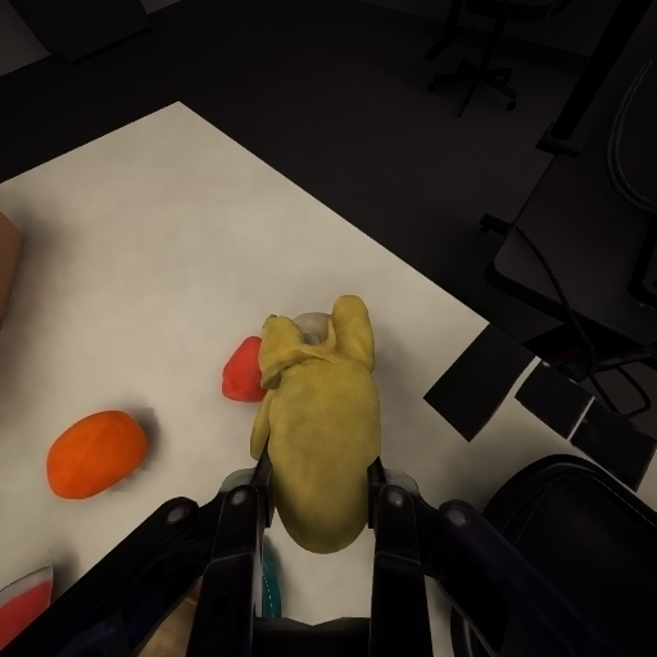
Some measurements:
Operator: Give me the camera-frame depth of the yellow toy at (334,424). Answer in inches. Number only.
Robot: 3.9
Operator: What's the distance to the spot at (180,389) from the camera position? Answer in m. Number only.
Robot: 0.220
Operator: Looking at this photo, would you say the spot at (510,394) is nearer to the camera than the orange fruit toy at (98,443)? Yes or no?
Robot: no
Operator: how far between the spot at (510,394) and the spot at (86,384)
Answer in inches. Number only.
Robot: 15.4
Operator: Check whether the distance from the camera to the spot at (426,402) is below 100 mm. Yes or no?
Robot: no
